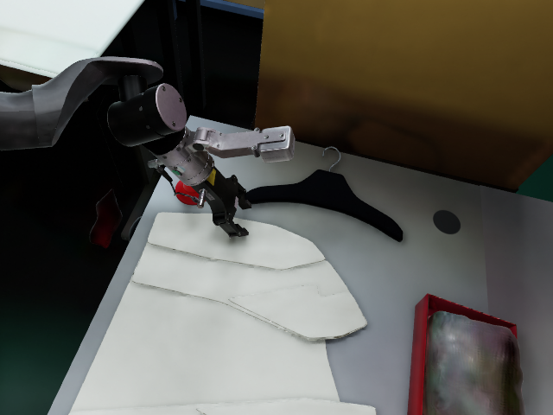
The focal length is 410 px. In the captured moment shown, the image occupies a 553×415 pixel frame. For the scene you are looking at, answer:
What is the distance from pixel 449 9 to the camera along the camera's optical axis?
594mm

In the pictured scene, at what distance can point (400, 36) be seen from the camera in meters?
0.644

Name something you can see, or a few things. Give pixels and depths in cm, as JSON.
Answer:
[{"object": "black clothes hanger", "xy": [335, 186], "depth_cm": 78.4}]

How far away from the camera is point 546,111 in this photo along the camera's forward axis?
0.699 metres

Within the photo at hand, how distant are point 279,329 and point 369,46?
0.481 m

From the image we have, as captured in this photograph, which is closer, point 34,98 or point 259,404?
point 34,98

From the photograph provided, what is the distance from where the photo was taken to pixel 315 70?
72.9cm

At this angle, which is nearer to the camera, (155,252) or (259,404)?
(259,404)

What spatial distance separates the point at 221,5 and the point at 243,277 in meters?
1.776

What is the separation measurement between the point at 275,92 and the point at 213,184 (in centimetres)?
27.8

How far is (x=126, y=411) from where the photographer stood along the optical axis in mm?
549

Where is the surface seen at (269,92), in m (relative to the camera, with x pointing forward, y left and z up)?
(0.794, 0.014, 0.224)

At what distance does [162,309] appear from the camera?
63.3cm

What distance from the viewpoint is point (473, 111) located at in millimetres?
729

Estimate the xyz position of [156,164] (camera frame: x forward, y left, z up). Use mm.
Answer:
(584, 172, 62)

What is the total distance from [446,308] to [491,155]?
1.113ft

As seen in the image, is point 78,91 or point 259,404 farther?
point 259,404

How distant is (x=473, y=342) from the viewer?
23.06 inches
